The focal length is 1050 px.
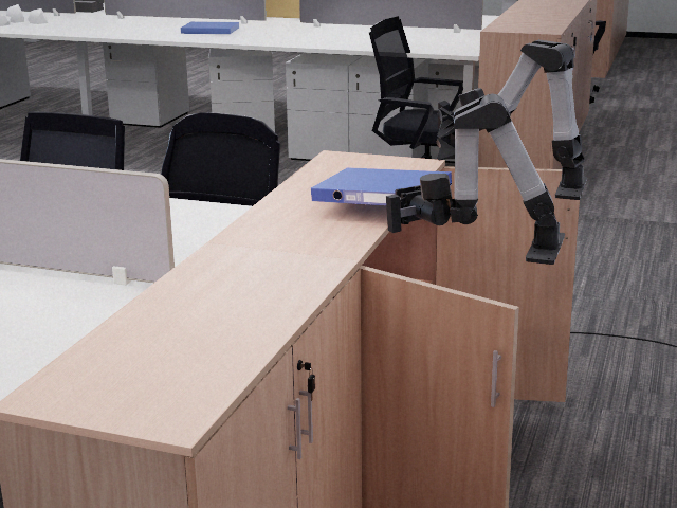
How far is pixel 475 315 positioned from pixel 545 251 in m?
0.293

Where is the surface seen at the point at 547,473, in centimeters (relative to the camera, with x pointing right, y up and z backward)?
(64.7, -67.9, -326.5)

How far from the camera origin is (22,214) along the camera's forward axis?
2.844 metres

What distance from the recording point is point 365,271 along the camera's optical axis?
2558 mm

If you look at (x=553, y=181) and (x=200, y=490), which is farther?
(x=553, y=181)

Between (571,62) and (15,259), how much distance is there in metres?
1.641

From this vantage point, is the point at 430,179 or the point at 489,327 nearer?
the point at 489,327

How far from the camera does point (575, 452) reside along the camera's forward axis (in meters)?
3.375

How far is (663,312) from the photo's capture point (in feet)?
14.277

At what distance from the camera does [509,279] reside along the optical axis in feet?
11.273

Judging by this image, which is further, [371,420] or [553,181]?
[553,181]

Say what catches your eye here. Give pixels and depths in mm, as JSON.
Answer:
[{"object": "closed cabinet door", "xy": [222, 479], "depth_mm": 1906}]

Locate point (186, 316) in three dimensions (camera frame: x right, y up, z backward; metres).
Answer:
(-0.326, -0.135, -2.264)

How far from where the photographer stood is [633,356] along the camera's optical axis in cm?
399.3

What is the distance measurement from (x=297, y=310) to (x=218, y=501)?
0.521 m

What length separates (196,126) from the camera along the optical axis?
3.734 m

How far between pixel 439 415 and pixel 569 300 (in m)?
1.041

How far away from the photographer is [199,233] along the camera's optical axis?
3.176 metres
